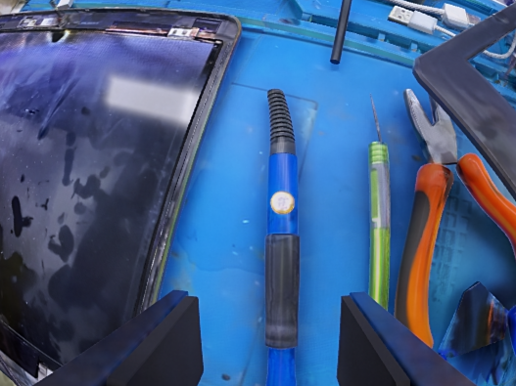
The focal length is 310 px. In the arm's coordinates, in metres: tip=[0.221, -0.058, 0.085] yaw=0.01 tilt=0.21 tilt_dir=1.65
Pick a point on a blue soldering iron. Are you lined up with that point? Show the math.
Blue soldering iron: at (281, 260)
Spot straight below the gripper: (273, 312)
Gap right in the image ≈ 0.003 m
Gap up in the image ≈ 0.020 m
Image right, in the arm's axes = (cos(yaw), sin(yaw)) = (cos(0.01), sin(0.01)) = (1.000, 0.010)
Image up, in the arm's axes = (-sin(yaw), cos(yaw)) = (-0.010, 1.000)
Move = gap right × image right + gap up × image up = 0.003 × (1.000, 0.010) + 0.020 × (-0.010, 1.000) = (0.003, 0.020) m
Goal = tip + move = (0.221, -0.058) + (0.003, 0.020) = (0.224, -0.038) m
Length of the move = √(0.003² + 0.020²) = 0.02022 m
Lined up (within 0.02 m)? 0.02022 ≥ 0.02, so no
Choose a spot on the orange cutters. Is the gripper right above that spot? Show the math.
Orange cutters: at (410, 269)
Spot straight below the gripper: (273, 312)
Gap right in the image ≈ 0.054 m
Gap up in the image ≈ 0.013 m
Image right, in the arm's axes = (cos(yaw), sin(yaw)) = (cos(0.01), sin(0.01)) = (1.000, 0.010)
Image up, in the arm's axes = (-sin(yaw), cos(yaw)) = (-0.010, 1.000)
Move = gap right × image right + gap up × image up = 0.054 × (1.000, 0.010) + 0.013 × (-0.010, 1.000) = (0.054, 0.014) m
Goal = tip + move = (0.221, -0.058) + (0.054, 0.014) = (0.275, -0.044) m
Length of the move = √(0.054² + 0.014²) = 0.056 m
Lined up (within 0.02 m)? 0.056 ≥ 0.02, so no
